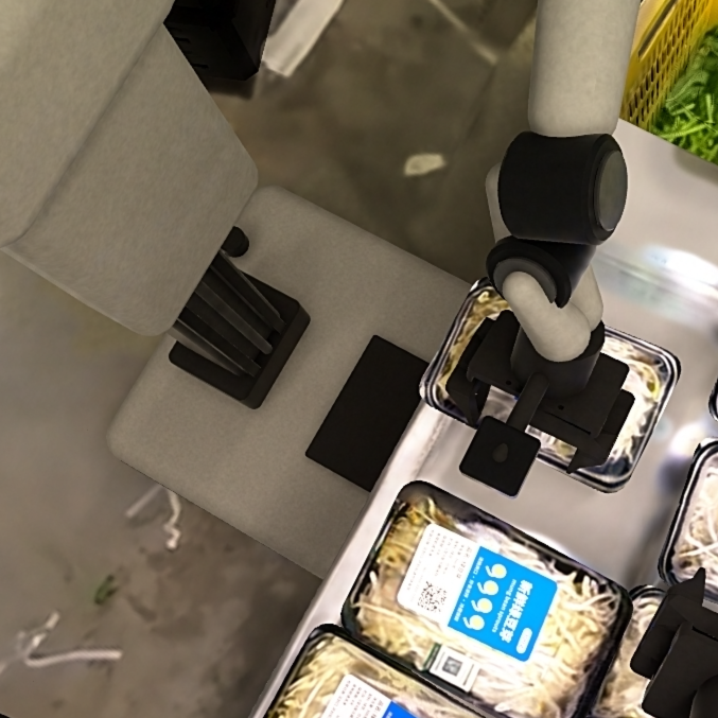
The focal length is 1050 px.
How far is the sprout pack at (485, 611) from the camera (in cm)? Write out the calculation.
Actual size ≈ 18.5 cm
Edge pixels: (370, 549), (604, 676)
Size in the image = √((604 − 370)² + (676 − 549)²) = 266 px
Depth = focal length × actual size / size in the image = 1050 × 18.5 / 266 = 73.0 cm
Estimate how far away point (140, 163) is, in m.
0.68
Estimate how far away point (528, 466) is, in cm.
67.9
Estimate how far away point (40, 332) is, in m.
1.77
